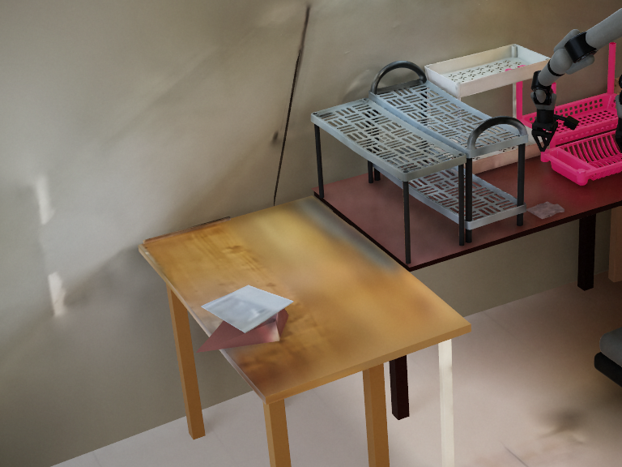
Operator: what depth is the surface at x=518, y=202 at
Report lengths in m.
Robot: 3.64 m
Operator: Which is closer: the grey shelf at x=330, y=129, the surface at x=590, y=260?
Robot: the grey shelf at x=330, y=129
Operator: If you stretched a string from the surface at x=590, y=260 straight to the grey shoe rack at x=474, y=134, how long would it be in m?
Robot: 1.44 m
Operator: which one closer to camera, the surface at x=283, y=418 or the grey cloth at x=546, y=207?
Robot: the surface at x=283, y=418
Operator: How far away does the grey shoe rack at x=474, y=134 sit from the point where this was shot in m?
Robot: 3.45 m
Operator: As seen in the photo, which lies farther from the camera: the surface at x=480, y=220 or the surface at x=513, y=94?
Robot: the surface at x=513, y=94
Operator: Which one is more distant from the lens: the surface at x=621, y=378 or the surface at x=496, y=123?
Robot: the surface at x=621, y=378
